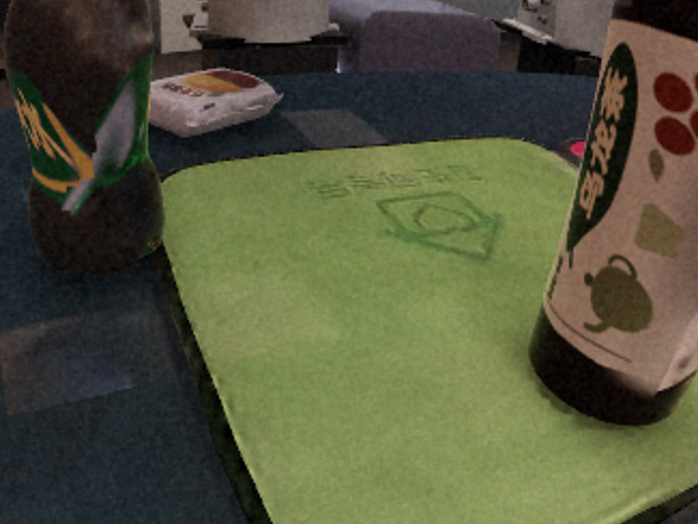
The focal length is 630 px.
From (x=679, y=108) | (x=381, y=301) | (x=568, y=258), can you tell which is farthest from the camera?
(x=381, y=301)

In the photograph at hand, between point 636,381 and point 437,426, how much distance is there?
6.9 cm

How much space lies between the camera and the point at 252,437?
0.188 m

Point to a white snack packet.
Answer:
[209, 108]

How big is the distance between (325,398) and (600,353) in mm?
93

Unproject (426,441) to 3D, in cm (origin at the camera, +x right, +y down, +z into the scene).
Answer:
(2.5, 5.7, 19.3)

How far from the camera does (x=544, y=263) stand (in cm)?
29.9

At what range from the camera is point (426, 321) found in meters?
0.249

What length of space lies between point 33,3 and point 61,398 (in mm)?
145

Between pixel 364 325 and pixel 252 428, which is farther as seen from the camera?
pixel 364 325

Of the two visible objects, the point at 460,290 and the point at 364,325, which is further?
the point at 460,290

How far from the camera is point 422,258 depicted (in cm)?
29.1

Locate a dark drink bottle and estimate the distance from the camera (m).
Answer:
[102,226], 0.244 m

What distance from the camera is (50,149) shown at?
0.227 metres

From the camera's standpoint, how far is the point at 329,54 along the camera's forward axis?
2.341 feet

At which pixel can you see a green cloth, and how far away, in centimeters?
(422, 267), 28.4 centimeters

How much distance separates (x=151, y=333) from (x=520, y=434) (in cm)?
14.1

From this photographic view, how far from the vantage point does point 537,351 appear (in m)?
0.219

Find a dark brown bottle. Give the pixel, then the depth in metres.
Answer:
[675, 211], 0.161 metres

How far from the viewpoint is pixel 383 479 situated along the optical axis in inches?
7.00

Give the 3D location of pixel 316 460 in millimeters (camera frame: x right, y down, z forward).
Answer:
(-10, 60, 182)
